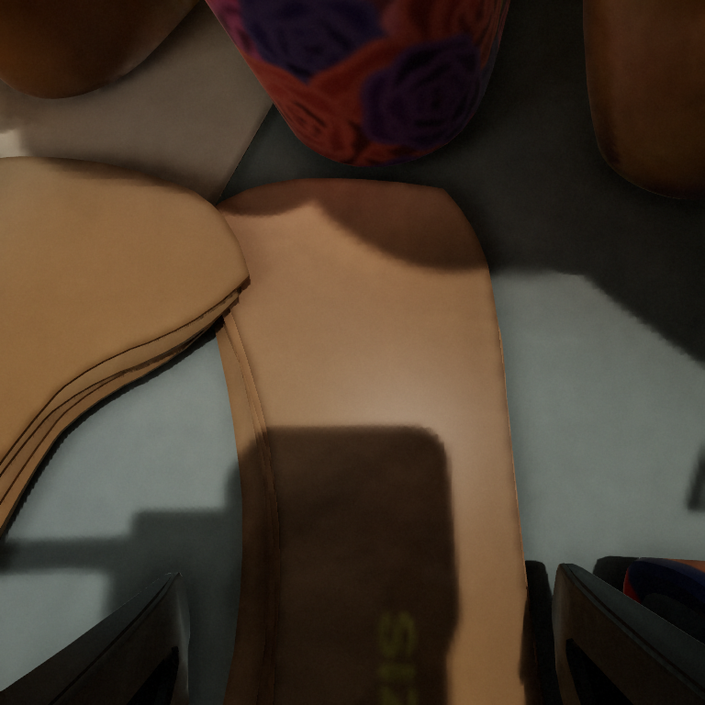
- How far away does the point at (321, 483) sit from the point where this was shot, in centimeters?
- 10.3cm.
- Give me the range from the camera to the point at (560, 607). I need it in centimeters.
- 8.8cm.
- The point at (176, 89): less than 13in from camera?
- Yes.
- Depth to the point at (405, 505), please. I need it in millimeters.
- 101mm.
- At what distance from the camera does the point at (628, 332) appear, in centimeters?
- 11.9cm.
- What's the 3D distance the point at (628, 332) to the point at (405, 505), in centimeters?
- 6.8cm.
